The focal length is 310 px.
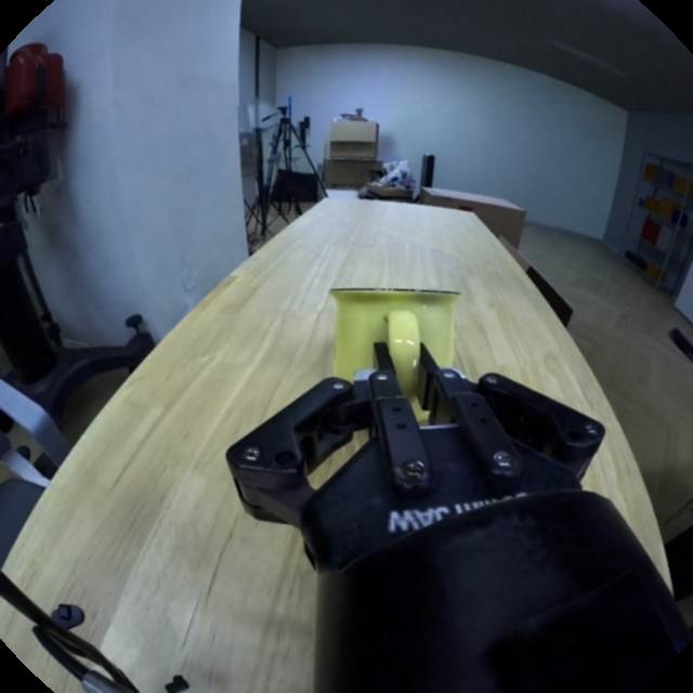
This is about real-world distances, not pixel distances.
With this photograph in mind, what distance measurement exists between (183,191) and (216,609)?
1.516 m

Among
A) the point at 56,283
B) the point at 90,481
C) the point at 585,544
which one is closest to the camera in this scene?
the point at 585,544

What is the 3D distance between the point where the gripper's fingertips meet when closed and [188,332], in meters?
0.269

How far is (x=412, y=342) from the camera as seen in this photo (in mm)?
149

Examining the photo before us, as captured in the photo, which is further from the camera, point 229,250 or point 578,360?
point 229,250

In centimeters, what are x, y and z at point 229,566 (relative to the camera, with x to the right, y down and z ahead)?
(-7.0, 13.2, 14.5)

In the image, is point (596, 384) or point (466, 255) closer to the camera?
point (596, 384)

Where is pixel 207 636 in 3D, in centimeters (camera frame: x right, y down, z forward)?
(-7.7, 16.0, 10.7)

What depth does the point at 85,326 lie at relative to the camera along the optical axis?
1.256 metres

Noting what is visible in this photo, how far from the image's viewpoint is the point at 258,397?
260 millimetres

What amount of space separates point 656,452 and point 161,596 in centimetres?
177.0

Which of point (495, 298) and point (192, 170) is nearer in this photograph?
point (495, 298)

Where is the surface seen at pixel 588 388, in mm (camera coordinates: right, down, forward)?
(268, 46, 271)

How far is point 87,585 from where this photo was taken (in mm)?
109

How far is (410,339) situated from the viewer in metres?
0.150

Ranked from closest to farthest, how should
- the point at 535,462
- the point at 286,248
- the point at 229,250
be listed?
1. the point at 535,462
2. the point at 286,248
3. the point at 229,250

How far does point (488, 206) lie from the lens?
1.511 metres

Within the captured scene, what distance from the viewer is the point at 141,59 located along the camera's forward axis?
0.618 metres

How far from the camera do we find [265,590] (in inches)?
5.35

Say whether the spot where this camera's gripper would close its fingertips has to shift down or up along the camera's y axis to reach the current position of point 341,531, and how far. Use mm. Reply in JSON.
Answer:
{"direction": "down", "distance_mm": 35}

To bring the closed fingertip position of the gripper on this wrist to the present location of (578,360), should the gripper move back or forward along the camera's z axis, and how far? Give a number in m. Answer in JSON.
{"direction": "forward", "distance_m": 0.137}

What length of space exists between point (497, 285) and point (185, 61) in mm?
1565

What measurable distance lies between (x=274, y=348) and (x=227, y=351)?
50 millimetres

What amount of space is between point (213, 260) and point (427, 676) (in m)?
1.795

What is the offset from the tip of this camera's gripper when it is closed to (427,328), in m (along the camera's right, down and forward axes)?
(0.020, -0.018, 0.011)

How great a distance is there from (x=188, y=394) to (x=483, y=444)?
0.838 feet

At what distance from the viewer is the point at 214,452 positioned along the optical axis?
0.696ft
